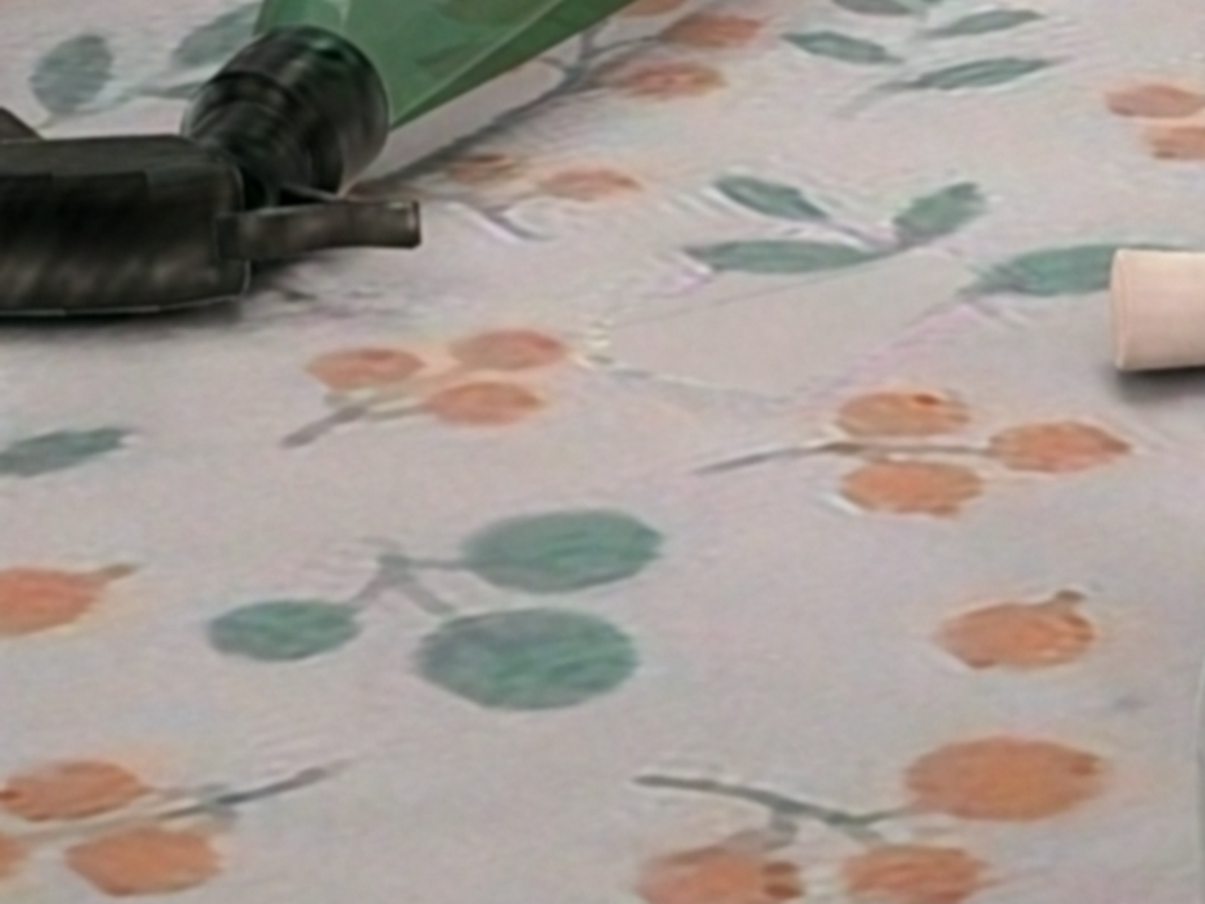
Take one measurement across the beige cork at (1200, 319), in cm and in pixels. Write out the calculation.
Real size ≈ 1.8 cm
Edges: (1200, 253), (1200, 364)
Apparent size = 364 - 253 = 111 px
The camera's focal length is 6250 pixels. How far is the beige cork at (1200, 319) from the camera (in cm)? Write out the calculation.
Depth = focal length · real size / apparent size = 6250 · 1.8 / 111 = 101.4 cm
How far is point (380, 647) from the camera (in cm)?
90.9
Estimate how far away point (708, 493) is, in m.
0.960
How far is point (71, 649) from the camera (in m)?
0.912
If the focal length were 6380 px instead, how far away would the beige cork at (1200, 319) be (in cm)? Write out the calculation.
Depth = focal length · real size / apparent size = 6380 · 1.8 / 111 = 103.5 cm
